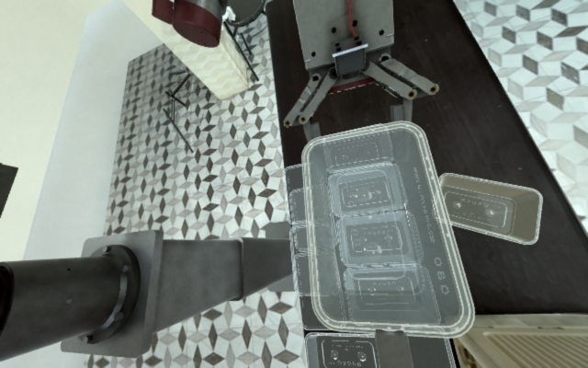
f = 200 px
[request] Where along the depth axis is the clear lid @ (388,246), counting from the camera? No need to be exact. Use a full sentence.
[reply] The range from the camera to the clear lid @ (388,246) is 7 inches.
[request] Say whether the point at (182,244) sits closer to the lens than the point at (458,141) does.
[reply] Yep
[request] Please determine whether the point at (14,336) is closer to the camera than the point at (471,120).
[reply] Yep
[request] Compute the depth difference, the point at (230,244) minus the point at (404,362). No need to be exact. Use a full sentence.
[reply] The depth of the point at (230,244) exceeds that of the point at (404,362) by 15 inches.
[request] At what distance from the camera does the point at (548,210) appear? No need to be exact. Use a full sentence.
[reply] The depth of the point at (548,210) is 16 inches.
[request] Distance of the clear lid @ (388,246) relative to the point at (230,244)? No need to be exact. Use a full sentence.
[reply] The actual distance between the point at (230,244) and the clear lid @ (388,246) is close to 17 inches.
